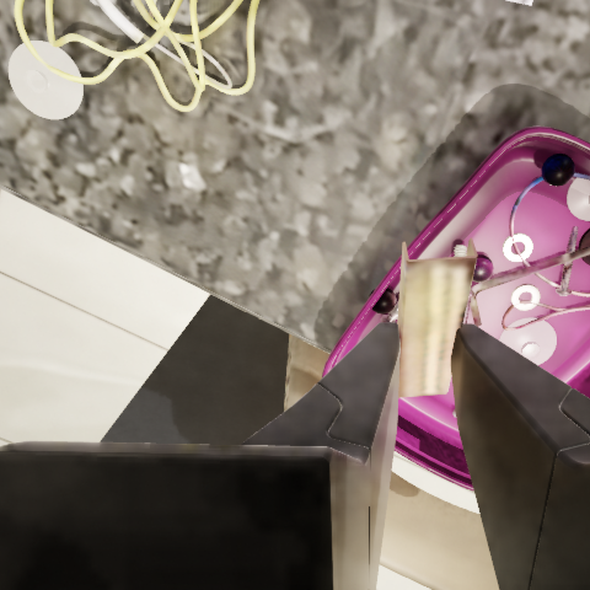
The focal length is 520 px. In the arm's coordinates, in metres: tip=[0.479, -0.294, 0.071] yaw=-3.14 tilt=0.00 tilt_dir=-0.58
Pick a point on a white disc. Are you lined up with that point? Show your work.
White disc: pixel (26, 74)
Where the gripper would land: (400, 192)
Offset right in the picture ≈ -0.159 m
Offset up in the picture ≈ 0.050 m
Picture right, in the arm's axes = (cos(yaw), sin(yaw)) = (cos(-3.14), sin(-3.14)) = (-1.000, -0.002)
Picture up, in the arm's axes = (-sin(yaw), cos(yaw)) = (0.002, -1.000)
Move = offset right × picture right + offset up × picture up = -0.159 × (-1.000, -0.002) + 0.050 × (0.002, -1.000) = (0.159, -0.050) m
New position = tip + move = (0.479, -0.294) + (0.159, -0.050) = (0.638, -0.344) m
Distance to move = √(0.159² + (-0.050)²) = 0.167 m
Lined up (within 0.02 m)? 0.167 ≥ 0.02, so no
